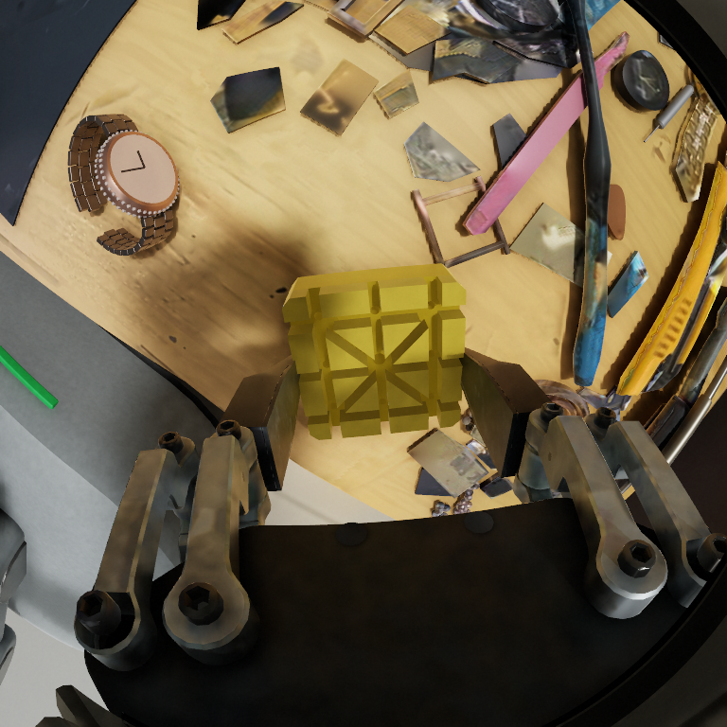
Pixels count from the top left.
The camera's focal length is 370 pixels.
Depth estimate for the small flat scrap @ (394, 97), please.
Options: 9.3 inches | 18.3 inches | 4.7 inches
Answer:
4.7 inches
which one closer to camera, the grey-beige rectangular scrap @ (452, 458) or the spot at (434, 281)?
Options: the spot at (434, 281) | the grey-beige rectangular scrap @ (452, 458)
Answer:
the spot at (434, 281)
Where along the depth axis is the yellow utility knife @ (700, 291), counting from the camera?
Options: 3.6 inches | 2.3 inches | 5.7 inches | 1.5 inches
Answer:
5.7 inches
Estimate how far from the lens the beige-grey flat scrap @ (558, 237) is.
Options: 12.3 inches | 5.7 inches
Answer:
5.7 inches
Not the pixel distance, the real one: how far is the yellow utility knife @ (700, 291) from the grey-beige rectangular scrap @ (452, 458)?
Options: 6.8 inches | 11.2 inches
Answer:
6.8 inches
